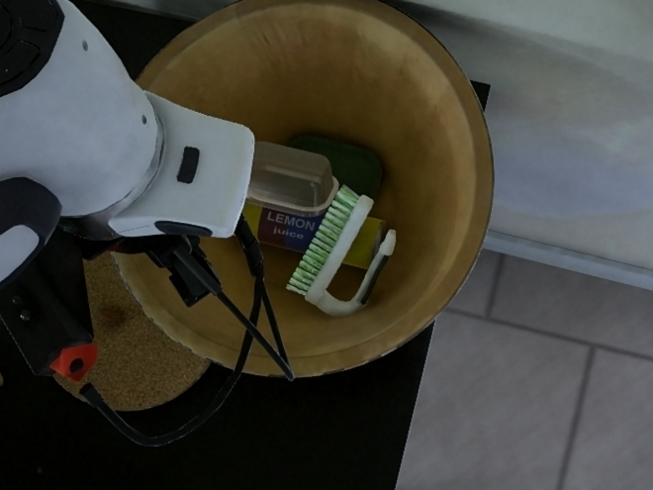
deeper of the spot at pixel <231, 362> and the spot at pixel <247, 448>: The spot at pixel <247, 448>
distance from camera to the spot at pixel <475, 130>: 82.4 centimeters
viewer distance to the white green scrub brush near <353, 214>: 85.9 centimeters
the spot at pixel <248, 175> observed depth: 60.5 centimeters
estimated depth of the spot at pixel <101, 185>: 55.6 centimeters
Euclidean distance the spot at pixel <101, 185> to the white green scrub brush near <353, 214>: 33.4 centimeters
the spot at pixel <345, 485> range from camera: 93.5 centimeters
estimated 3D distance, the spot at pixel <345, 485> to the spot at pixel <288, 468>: 5.3 centimeters
